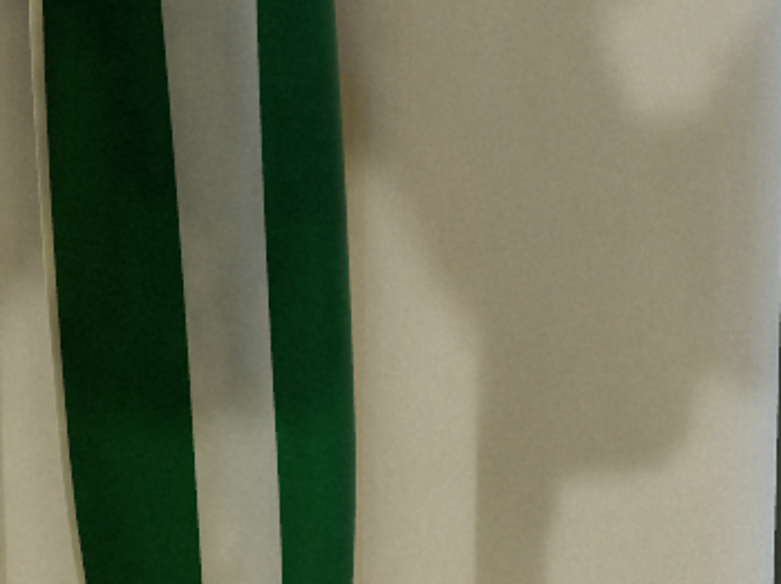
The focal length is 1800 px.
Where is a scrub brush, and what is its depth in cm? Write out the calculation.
Position in the image: (251, 271)
Endpoints: (62, 483), (355, 467)
Span in the image = √((355 - 62)² + (483 - 467)²) = 293 px
True span ≈ 2.3 cm
Distance from the camera = focal length × true span / span in the image = 1800 × 2.3 / 293 = 14.1 cm
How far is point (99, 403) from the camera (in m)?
0.141
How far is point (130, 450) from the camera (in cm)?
14.0
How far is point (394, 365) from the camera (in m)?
0.176
